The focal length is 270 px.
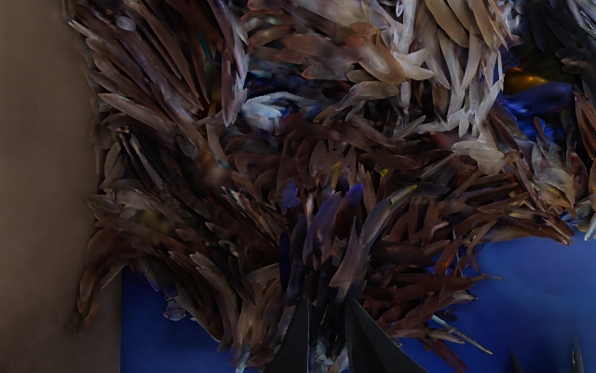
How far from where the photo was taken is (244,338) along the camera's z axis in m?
0.157

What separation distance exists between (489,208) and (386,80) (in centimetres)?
10.6

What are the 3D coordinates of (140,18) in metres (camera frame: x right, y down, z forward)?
(-0.092, -0.098, 0.155)

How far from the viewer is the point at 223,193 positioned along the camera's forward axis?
0.148m

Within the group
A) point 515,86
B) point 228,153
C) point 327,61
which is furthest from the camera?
point 515,86

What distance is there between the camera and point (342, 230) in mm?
109

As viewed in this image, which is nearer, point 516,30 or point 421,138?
point 421,138

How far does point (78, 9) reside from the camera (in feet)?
0.479

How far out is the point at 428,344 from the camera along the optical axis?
6.90 inches

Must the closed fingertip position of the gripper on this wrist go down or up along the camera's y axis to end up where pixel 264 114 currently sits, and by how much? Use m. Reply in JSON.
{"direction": "up", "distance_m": 0.093}

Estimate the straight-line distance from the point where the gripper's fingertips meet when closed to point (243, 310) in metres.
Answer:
0.064

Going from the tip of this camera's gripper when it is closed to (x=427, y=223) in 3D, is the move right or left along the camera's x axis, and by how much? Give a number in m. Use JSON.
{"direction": "right", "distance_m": 0.073}

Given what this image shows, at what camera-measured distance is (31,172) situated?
128 mm

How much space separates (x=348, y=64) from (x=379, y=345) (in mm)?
126

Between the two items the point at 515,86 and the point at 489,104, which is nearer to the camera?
the point at 489,104

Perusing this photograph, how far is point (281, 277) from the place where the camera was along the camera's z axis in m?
0.107

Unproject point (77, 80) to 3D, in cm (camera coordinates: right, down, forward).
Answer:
(-12.9, -6.2, 15.6)

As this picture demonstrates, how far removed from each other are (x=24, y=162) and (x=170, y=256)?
8.0 cm

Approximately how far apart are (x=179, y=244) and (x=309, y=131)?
0.097 m

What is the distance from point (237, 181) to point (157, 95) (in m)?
0.072

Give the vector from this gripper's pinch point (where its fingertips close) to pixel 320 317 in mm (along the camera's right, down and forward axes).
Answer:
(-3, 0, -7)

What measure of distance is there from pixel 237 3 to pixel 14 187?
5.40 inches

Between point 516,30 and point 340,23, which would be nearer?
point 340,23

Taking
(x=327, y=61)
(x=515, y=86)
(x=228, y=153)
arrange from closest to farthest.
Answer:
(x=327, y=61) → (x=228, y=153) → (x=515, y=86)

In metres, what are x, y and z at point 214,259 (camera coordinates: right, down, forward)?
(-0.047, 0.041, 0.149)

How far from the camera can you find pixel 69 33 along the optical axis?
0.150 m

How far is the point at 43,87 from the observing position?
13.4 cm
